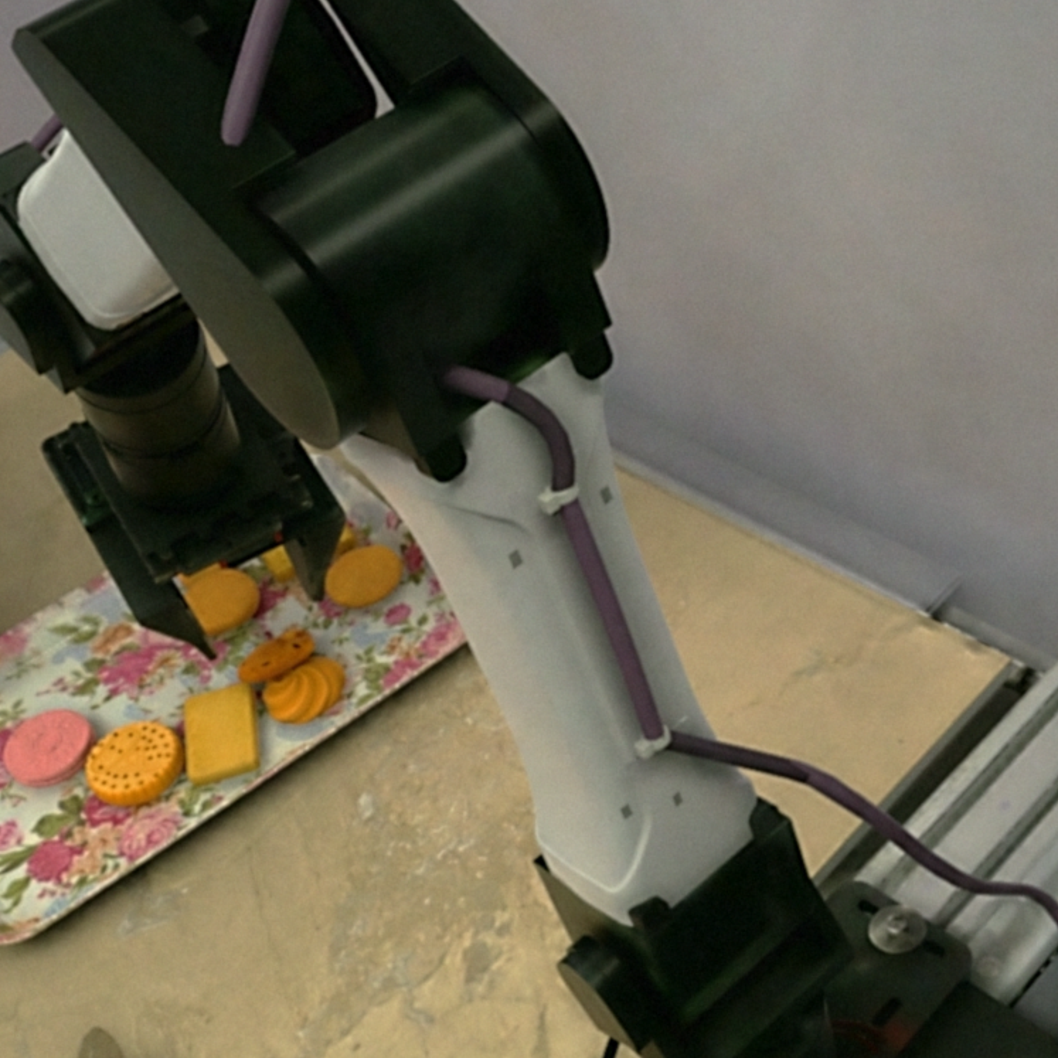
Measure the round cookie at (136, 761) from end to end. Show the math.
True size ≈ 4.8 cm
Edge pixels: (92, 791), (176, 735)
Size in the image = √((176 - 92)² + (791 - 735)²) = 101 px
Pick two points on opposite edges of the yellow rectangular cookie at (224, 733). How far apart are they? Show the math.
True size ≈ 3.8 cm
Edge pixels: (185, 737), (258, 731)
Size in the image = √((258 - 185)² + (737 - 731)²) = 73 px
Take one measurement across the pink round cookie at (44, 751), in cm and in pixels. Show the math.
True size ≈ 4.5 cm
Edge pixels: (10, 772), (90, 724)
Size in the image = √((90 - 10)² + (772 - 724)²) = 93 px
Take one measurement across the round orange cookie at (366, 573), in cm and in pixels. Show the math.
True size ≈ 4.4 cm
Edge pixels: (337, 603), (391, 549)
Size in the image = √((391 - 337)² + (603 - 549)²) = 76 px
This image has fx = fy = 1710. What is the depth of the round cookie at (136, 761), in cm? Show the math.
Distance = focal length · true size / size in the image = 1710 · 4.8 / 101 = 81.3 cm
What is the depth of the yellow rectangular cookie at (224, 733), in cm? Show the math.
Distance = focal length · true size / size in the image = 1710 · 3.8 / 73 = 89.0 cm
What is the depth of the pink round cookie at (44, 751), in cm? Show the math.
Distance = focal length · true size / size in the image = 1710 · 4.5 / 93 = 82.7 cm
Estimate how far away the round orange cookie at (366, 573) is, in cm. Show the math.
Distance = focal length · true size / size in the image = 1710 · 4.4 / 76 = 99.0 cm
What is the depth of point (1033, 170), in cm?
68.0
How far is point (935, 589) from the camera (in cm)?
90.1
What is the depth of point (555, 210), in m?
0.431
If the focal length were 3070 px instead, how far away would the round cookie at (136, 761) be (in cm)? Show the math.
Distance = focal length · true size / size in the image = 3070 · 4.8 / 101 = 145.9 cm
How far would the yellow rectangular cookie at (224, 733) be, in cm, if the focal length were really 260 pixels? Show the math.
Distance = focal length · true size / size in the image = 260 · 3.8 / 73 = 13.5 cm
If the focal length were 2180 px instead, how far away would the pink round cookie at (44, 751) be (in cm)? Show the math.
Distance = focal length · true size / size in the image = 2180 · 4.5 / 93 = 105.5 cm
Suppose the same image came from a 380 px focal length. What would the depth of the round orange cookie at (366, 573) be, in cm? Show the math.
Distance = focal length · true size / size in the image = 380 · 4.4 / 76 = 22.0 cm
